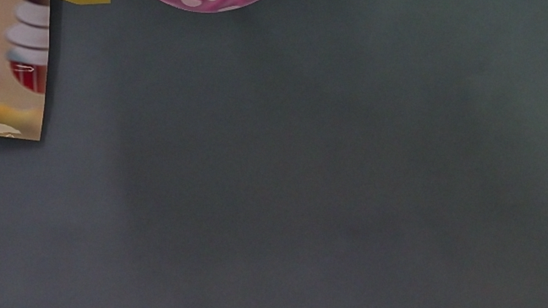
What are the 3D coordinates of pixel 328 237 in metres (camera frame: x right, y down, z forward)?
(0.009, 0.013, 0.214)

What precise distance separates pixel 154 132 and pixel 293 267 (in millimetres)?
35

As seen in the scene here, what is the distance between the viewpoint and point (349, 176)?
0.221 m

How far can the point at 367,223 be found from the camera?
216mm

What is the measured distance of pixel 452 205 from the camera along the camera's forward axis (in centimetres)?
21.8

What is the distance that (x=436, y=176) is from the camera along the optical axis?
22.2 cm

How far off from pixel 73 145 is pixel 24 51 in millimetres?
19

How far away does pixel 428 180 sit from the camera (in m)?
0.221

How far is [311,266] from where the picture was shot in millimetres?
210

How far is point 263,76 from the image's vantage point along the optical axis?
0.768 ft

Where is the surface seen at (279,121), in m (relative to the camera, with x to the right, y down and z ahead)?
(0.001, -0.005, 0.228)

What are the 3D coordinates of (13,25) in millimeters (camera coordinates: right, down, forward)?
(-44, -21, 230)

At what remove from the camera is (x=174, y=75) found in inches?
9.19

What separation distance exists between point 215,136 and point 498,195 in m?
0.048

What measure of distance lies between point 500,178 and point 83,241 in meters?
0.068

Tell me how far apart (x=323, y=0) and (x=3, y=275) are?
3.08 inches

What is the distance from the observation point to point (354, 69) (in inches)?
9.28

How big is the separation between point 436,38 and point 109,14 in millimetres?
58
